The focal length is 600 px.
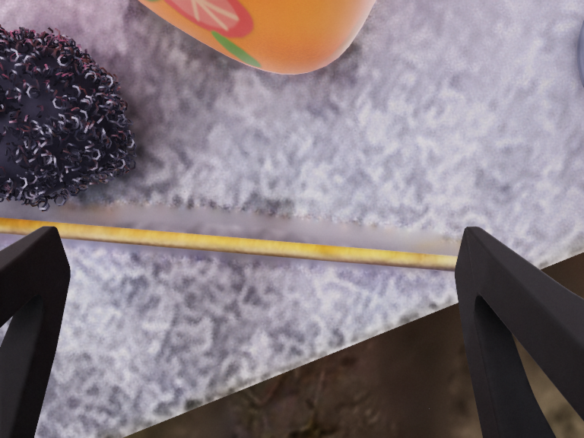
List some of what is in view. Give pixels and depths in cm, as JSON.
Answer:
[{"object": "thin yellow-tan stick", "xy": [105, 236], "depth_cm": 22.1}]

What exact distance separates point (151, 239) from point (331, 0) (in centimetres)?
10.9

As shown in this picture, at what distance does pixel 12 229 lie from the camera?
0.221 metres

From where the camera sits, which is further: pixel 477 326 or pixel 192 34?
pixel 192 34

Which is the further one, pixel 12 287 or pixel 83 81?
pixel 83 81

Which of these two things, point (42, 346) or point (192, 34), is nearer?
point (42, 346)

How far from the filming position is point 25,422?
0.371ft

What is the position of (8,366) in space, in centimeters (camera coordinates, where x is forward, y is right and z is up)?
(11.4, -5.4, -2.8)

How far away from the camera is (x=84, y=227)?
0.728 feet

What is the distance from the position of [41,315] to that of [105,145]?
0.100m

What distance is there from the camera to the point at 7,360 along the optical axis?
0.375 feet

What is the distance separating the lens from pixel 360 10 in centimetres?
18.2

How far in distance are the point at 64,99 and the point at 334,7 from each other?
0.309 feet

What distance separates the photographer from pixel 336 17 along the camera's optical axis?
173 millimetres

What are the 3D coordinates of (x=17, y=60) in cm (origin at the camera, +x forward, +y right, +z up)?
(19.7, -9.0, 5.2)

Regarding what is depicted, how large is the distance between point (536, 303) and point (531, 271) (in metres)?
0.012

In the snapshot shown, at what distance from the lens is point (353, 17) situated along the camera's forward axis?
0.181 m

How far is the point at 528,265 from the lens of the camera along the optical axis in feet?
0.342
